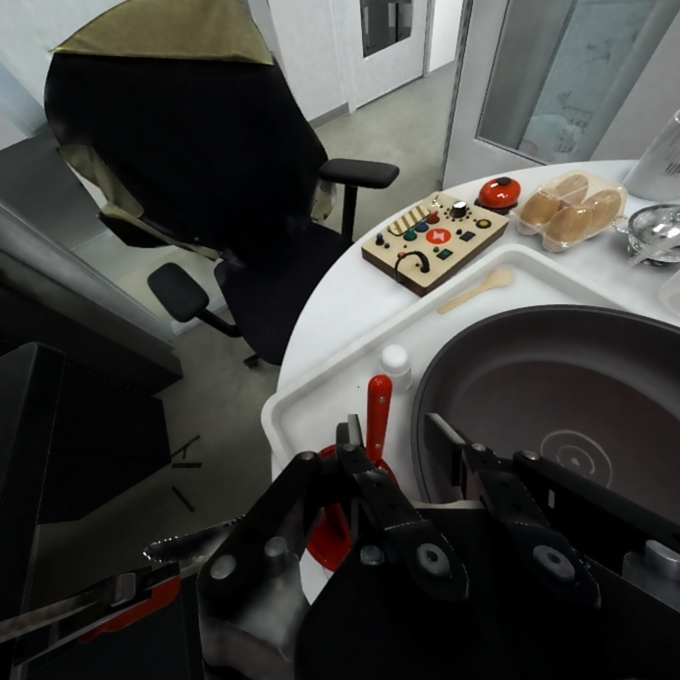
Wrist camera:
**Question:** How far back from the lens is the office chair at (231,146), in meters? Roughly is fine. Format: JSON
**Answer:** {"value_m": 0.70}

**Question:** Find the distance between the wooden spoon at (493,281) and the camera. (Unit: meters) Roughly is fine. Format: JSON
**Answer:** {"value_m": 0.38}

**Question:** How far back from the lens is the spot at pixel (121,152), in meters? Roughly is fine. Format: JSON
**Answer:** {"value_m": 0.58}

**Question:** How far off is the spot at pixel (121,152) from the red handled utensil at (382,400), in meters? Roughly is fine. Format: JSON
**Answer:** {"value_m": 0.86}

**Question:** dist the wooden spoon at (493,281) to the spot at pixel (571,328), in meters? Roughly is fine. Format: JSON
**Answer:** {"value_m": 0.12}

